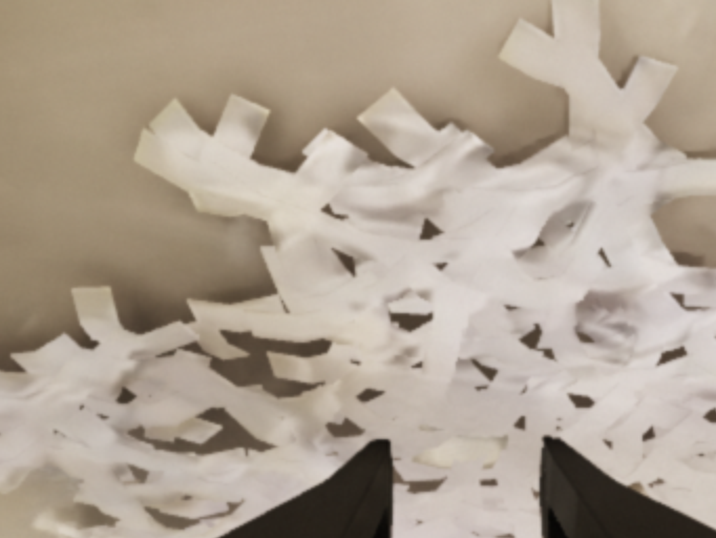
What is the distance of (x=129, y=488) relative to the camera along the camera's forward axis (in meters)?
0.191

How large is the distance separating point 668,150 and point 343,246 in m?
0.050

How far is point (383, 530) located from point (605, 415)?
0.147 ft

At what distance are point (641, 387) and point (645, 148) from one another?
5.2cm

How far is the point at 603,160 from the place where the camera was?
132 mm

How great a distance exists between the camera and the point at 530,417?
0.567 ft

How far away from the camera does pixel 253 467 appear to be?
0.590 feet

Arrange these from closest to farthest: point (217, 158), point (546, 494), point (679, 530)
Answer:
point (679, 530) < point (217, 158) < point (546, 494)

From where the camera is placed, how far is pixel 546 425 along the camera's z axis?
17.5 centimetres

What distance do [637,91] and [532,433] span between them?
74mm

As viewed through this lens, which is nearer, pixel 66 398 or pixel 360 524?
pixel 360 524

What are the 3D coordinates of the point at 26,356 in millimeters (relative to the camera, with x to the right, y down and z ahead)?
(-58, 16, 175)

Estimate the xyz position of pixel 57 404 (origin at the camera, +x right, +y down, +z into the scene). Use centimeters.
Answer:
(-5.4, 2.4, 17.7)

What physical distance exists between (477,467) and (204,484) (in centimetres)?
5.2

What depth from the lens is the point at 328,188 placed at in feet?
0.455

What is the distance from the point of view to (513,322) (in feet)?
0.513

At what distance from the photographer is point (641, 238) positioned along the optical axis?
144 millimetres

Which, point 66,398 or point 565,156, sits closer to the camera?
point 565,156

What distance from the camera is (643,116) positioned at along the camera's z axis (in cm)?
12.9

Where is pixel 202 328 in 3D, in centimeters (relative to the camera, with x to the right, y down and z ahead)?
(-2.6, 1.0, 16.6)

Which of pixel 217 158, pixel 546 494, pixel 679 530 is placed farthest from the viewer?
pixel 546 494

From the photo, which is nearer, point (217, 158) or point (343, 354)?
point (217, 158)
